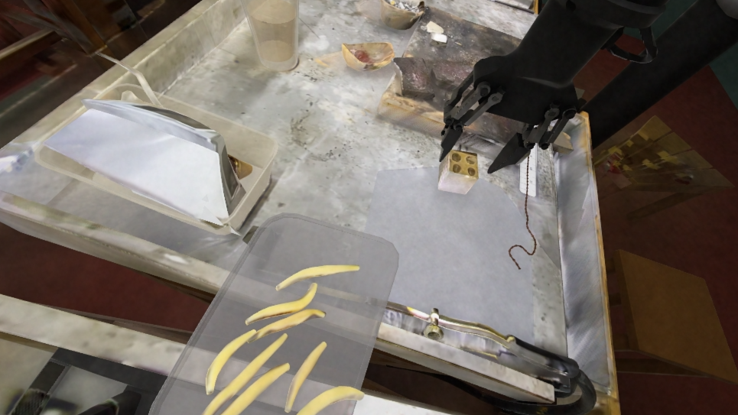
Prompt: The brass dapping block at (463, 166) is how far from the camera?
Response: 32.6 cm.

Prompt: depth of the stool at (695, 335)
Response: It's roughly 80.1 cm from the lens.

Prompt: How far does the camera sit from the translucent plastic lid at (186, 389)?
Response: Somewhere near 17.8 cm.

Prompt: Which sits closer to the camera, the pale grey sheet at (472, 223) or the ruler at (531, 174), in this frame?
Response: Looks like the pale grey sheet.

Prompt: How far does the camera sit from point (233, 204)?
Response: That's 26.9 cm.

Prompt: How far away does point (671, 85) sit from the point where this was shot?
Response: Estimated at 67.3 cm.

